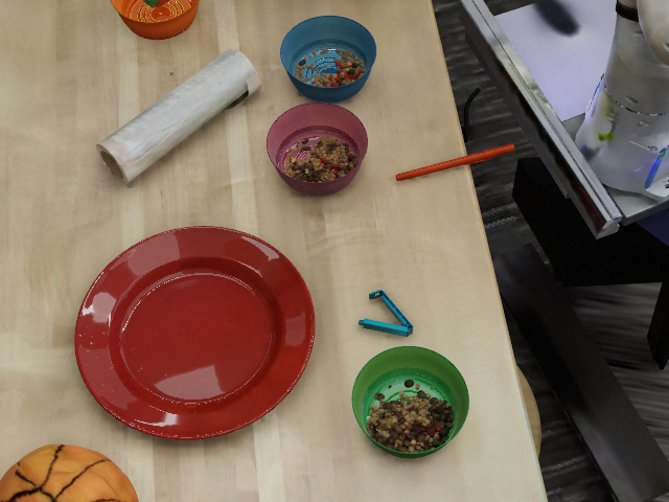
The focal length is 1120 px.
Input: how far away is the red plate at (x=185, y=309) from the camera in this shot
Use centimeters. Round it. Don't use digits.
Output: one hundred twenty-four centimetres
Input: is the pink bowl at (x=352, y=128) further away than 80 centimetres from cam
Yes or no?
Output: yes
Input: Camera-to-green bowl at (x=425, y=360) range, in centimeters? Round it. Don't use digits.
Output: one hundred seventeen centimetres
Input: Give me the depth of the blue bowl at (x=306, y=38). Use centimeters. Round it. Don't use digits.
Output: one hundred forty-two centimetres
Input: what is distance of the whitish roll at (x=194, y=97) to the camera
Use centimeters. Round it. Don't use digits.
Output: one hundred thirty-four centimetres
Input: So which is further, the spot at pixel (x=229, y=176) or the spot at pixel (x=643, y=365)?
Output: the spot at pixel (x=643, y=365)
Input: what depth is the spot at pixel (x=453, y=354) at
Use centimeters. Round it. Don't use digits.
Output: one hundred twenty-one centimetres
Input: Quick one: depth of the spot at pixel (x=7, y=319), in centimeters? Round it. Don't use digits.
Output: one hundred twenty-four centimetres
